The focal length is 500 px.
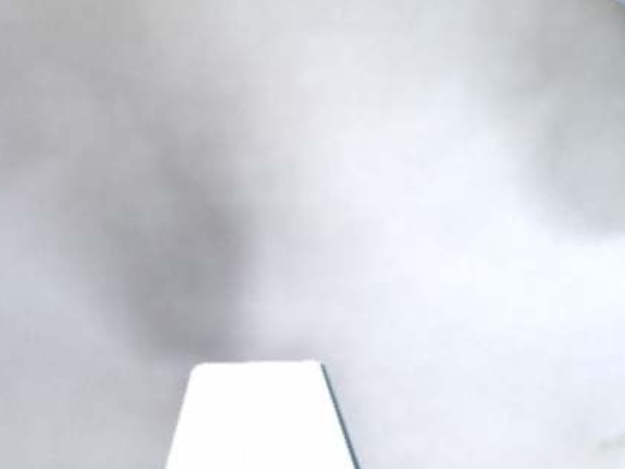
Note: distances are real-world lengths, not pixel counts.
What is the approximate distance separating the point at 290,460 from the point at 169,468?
18 mm

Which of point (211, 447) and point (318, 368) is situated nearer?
point (211, 447)

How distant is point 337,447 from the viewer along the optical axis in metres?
0.077

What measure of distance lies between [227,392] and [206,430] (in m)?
0.014

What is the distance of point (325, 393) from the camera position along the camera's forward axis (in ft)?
0.310

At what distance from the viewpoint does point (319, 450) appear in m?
0.076

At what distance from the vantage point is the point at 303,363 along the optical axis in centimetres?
10.7

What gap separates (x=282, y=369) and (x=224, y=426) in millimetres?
25

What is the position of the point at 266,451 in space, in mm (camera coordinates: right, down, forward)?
(-7, 34, 75)

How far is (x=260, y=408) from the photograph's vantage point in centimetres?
8.8

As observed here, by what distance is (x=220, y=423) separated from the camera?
82 millimetres

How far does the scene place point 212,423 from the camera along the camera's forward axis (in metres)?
0.082

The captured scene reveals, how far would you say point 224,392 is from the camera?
9.3cm

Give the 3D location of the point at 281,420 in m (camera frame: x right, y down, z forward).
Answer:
(-0.006, 0.033, 0.084)

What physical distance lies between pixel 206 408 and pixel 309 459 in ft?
0.076

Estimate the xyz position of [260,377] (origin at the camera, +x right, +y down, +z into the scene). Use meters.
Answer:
(-0.011, 0.030, 0.100)

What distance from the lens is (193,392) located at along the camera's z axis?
0.306 feet
